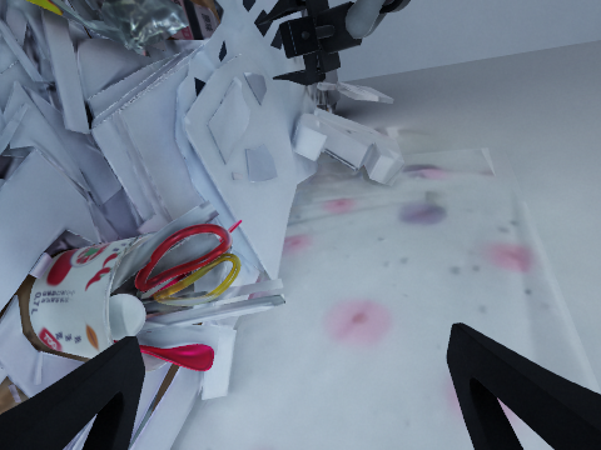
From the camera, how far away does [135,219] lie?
45.1cm

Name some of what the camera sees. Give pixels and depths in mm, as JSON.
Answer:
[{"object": "red handled scissors", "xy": [152, 283], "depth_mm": 361}, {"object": "white foam box model", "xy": [352, 151], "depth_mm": 947}]

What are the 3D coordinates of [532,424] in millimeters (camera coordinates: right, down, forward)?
(45, 39, 78)

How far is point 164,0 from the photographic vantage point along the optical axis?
424 millimetres

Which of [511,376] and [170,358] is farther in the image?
[170,358]

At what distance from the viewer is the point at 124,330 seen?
322 millimetres

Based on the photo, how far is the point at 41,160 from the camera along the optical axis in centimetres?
33.7

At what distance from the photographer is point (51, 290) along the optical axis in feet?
1.08

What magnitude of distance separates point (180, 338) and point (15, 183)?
191 mm

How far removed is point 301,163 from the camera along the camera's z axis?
962 millimetres

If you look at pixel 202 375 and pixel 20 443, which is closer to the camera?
pixel 20 443

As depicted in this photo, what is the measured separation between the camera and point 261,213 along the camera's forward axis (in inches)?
25.62

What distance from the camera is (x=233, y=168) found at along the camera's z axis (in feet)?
1.88

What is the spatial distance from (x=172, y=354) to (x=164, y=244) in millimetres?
102

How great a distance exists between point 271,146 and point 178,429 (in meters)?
0.48

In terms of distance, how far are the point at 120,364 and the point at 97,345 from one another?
25.1 cm

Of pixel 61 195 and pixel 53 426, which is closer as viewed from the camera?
pixel 53 426

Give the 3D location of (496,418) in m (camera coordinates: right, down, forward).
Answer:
(0.048, 0.047, 0.099)
